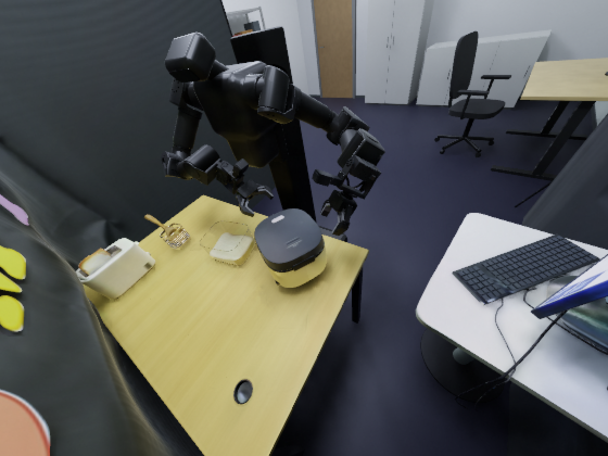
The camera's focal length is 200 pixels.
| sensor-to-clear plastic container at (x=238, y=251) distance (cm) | 88 |
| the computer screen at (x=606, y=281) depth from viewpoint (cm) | 35 |
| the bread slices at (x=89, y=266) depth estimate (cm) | 84 |
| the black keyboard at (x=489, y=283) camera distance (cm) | 67 |
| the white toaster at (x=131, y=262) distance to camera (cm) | 93 |
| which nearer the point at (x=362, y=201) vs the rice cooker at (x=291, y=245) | rice cooker at (x=291, y=245) |
